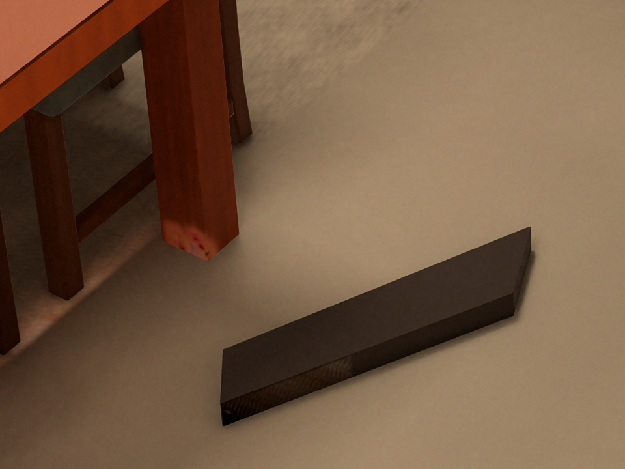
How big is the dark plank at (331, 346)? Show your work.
Actual size ≈ 44.5 cm
Edge pixels: (220, 391), (526, 269)
Size in pixels = √((526 - 220)² + (391 - 269)²) = 329 px
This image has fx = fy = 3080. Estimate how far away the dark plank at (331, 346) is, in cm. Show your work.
Distance = focal length · actual size / size in pixels = 3080 · 44.5 / 329 = 416.6 cm
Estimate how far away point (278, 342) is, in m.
3.937
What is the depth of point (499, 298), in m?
3.974
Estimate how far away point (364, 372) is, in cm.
394.1
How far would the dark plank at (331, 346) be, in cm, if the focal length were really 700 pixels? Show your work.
Distance = focal length · actual size / size in pixels = 700 · 44.5 / 329 = 94.7 cm
